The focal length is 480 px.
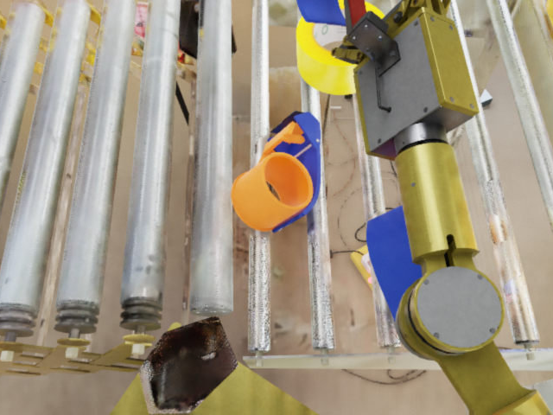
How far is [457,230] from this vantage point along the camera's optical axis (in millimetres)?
357

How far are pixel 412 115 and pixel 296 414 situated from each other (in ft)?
2.105

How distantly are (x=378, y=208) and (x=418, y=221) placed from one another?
0.208 meters

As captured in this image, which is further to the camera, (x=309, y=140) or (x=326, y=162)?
(x=326, y=162)

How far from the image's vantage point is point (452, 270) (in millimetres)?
360

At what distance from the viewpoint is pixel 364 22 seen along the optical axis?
0.413 meters

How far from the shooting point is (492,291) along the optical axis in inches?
13.87

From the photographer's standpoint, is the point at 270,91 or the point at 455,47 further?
the point at 270,91

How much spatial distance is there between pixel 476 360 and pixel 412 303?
0.244 feet

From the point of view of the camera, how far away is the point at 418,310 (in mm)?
352

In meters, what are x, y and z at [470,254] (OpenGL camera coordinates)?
(0.144, -0.035, -0.364)

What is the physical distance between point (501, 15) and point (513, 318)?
43.4 cm

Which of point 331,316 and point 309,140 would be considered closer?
point 331,316

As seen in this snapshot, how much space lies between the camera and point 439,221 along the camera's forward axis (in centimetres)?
36.0

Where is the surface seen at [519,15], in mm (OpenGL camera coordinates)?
(369, 291, -743)

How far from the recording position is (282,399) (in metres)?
0.868

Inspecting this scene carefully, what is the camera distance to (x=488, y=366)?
0.376 metres
